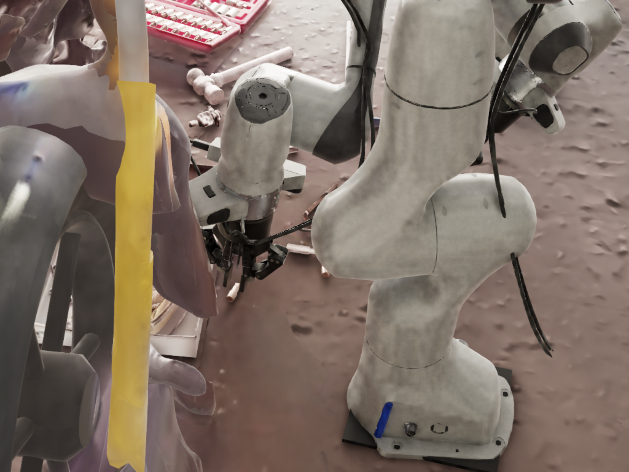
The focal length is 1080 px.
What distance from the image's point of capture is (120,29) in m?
0.982

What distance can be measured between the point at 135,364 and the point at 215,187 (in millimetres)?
388

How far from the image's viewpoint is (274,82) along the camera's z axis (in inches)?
52.70

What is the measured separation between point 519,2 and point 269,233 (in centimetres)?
45.2

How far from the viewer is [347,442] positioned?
55.69 inches

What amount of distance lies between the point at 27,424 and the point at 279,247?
21.30 inches

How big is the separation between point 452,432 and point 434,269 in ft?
0.961

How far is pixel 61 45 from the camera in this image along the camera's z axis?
181.2 cm

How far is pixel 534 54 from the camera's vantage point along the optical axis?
141.0 centimetres

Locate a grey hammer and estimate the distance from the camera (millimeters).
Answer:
[214, 93], 1872 millimeters

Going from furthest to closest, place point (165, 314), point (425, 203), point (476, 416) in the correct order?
point (165, 314), point (476, 416), point (425, 203)

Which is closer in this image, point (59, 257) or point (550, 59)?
point (59, 257)

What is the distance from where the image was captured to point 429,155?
1095mm

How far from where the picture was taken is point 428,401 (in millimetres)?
1358

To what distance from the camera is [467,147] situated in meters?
1.100

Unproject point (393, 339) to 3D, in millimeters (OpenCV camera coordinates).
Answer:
(94, 124, 1296)

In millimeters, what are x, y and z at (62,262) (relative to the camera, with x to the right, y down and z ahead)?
(-266, 28, 1141)

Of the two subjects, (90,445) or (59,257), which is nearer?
(59,257)
